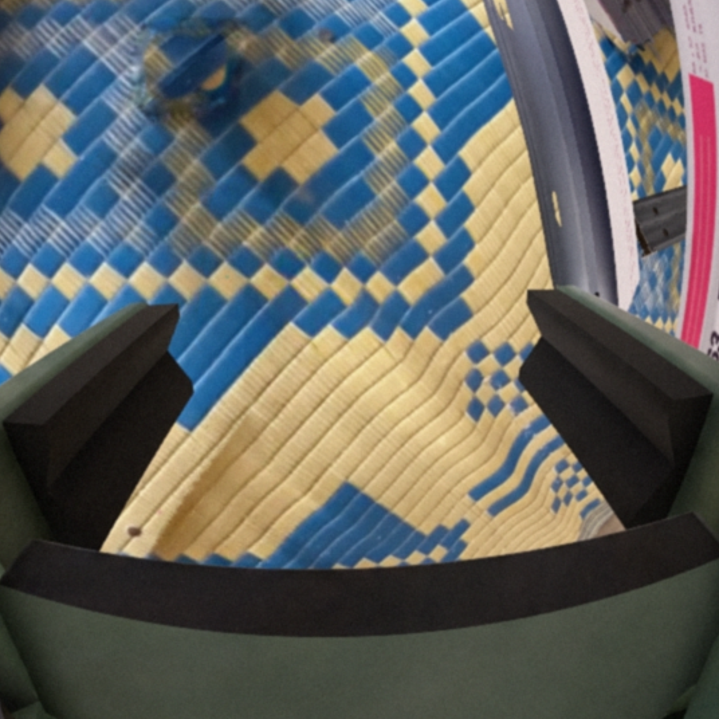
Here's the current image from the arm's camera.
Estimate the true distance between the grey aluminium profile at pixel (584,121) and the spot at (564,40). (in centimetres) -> Measured point to point, the grey aluminium profile at pixel (584,121) and the spot at (564,40) are 6.4 cm apart.
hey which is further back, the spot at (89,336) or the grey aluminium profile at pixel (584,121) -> Between the spot at (89,336) and the grey aluminium profile at pixel (584,121), the object deeper in the scene is the grey aluminium profile at pixel (584,121).
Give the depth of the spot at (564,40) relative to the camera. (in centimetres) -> Relative to the camera, the spot at (564,40) sits at a depth of 23.8 cm.
